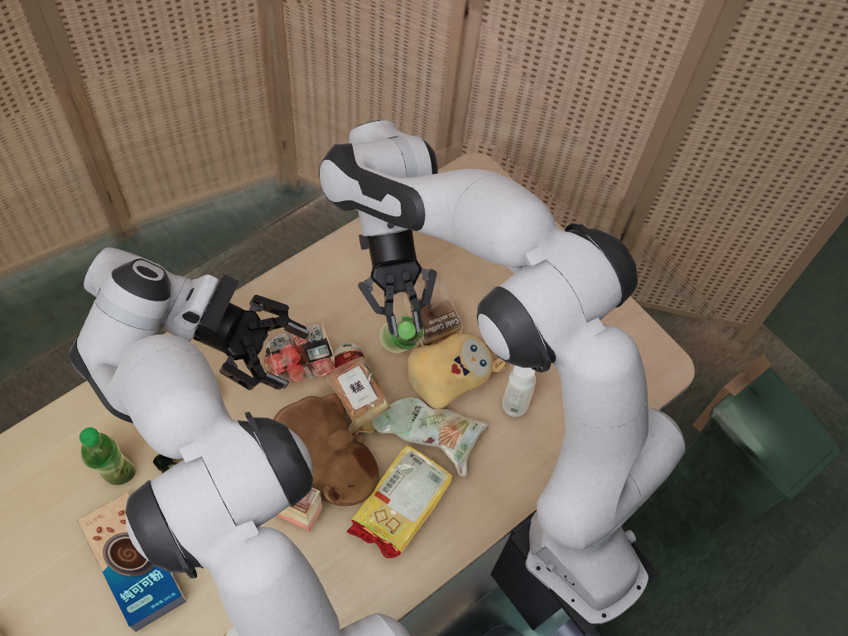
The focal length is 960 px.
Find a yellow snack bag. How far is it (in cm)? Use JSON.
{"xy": [421, 474], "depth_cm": 170.4}
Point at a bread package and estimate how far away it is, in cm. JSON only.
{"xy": [368, 399], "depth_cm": 171.5}
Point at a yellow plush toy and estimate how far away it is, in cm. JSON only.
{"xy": [459, 375], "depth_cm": 177.5}
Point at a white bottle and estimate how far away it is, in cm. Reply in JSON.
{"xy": [522, 392], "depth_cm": 172.6}
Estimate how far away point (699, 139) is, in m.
2.087
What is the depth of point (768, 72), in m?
1.883
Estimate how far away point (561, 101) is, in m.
2.116
